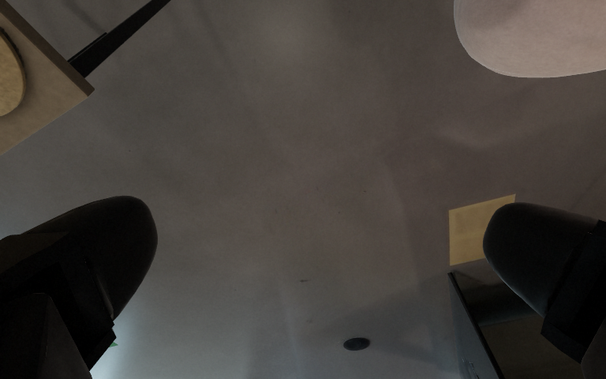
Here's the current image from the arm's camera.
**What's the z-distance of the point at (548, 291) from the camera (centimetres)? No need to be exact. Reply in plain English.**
Maybe 7 cm.

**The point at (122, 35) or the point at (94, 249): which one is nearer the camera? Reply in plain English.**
The point at (94, 249), I think.

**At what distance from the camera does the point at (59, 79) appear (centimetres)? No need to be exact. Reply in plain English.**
That's 36 cm.

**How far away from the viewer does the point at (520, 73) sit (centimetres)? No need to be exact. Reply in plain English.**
Depth: 12 cm.

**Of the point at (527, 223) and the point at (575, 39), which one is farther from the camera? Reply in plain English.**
The point at (575, 39) is further.

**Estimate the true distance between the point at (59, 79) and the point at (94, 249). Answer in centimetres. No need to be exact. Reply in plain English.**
Straight line: 39 cm.

